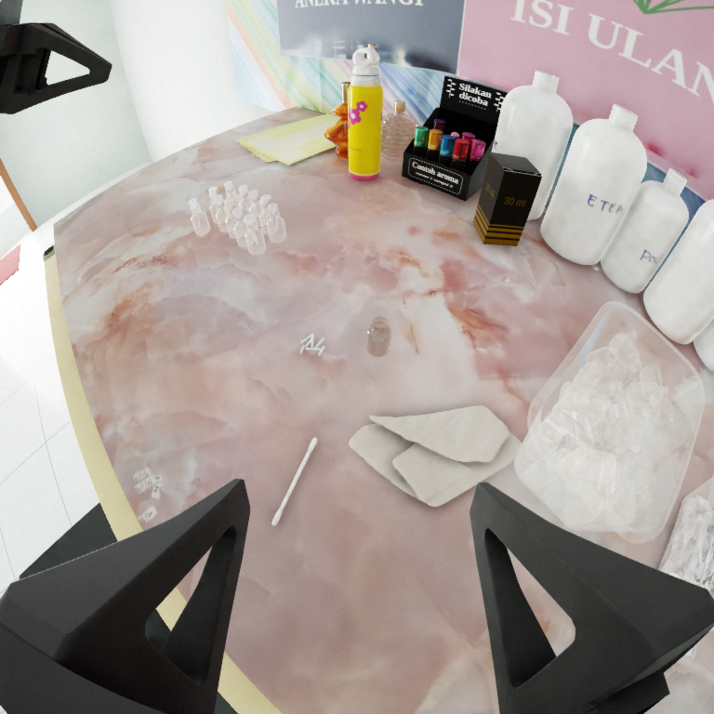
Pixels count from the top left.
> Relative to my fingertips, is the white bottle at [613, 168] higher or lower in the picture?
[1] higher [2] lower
1
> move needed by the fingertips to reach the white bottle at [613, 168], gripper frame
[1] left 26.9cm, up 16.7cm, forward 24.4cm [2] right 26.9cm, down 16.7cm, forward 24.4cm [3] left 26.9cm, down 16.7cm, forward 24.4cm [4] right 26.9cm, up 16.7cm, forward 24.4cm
4
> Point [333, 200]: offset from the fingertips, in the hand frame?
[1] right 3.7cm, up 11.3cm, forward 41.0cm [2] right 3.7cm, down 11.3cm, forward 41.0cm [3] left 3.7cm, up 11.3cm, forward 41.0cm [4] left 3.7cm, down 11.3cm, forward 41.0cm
3
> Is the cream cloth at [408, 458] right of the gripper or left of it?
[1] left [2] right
2
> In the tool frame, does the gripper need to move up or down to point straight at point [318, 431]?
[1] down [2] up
1
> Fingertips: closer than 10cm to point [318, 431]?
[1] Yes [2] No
2
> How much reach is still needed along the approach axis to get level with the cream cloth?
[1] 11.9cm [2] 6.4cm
1
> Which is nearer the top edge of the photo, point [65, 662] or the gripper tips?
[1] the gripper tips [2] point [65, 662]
1
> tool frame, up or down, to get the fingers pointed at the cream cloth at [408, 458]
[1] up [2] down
2
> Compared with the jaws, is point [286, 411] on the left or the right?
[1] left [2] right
1
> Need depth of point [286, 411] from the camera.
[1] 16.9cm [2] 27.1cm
2
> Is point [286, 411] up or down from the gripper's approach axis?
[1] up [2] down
2
